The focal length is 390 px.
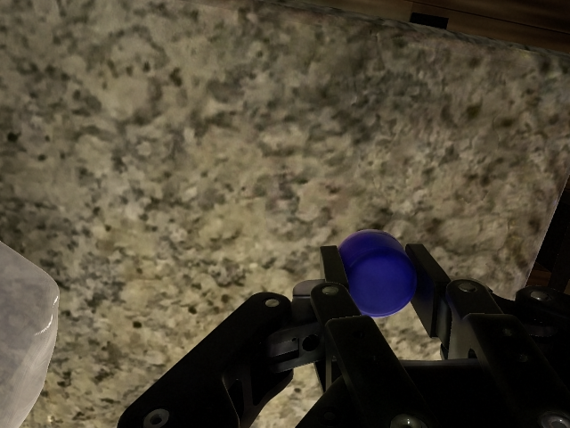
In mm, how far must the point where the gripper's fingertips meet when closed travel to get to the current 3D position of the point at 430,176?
61

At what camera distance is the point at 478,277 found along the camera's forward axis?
0.212 meters

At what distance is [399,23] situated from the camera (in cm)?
17.8

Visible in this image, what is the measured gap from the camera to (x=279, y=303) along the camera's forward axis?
116 mm

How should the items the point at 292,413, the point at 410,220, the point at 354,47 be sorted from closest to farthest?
1. the point at 354,47
2. the point at 410,220
3. the point at 292,413

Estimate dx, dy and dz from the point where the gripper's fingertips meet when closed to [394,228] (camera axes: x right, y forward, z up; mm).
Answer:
(21, 35, 15)

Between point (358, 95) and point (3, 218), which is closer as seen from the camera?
point (358, 95)

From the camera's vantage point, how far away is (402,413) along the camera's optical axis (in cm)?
7.0

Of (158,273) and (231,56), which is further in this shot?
(158,273)

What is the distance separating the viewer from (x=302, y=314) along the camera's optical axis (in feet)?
0.392

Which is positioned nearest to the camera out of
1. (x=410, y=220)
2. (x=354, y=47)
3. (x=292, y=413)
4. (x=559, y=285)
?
(x=354, y=47)

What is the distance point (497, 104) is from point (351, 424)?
0.167 meters

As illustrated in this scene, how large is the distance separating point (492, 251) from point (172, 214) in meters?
0.169

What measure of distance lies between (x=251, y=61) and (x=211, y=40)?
20 mm

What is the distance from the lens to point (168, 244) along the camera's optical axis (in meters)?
0.208

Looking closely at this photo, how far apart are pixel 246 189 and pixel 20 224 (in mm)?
120

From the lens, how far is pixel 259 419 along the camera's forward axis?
24.2 centimetres

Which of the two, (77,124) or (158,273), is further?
(158,273)

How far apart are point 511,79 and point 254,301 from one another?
6.22 inches

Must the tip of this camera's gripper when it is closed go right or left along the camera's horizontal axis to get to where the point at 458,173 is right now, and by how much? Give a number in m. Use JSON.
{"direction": "right", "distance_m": 0.050}

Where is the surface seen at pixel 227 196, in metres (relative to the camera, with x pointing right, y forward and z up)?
(-0.029, 0.199, 0.009)

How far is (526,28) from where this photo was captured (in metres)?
1.010

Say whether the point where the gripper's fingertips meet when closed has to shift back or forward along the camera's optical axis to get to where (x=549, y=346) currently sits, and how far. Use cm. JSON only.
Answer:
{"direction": "back", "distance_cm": 5.5}

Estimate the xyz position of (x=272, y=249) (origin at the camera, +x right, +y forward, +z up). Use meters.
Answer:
(-0.006, 0.208, -0.019)

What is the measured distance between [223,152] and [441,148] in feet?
0.351

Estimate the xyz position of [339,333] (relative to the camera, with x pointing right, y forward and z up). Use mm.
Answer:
(13, 93, -29)

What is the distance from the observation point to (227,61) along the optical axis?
180 millimetres
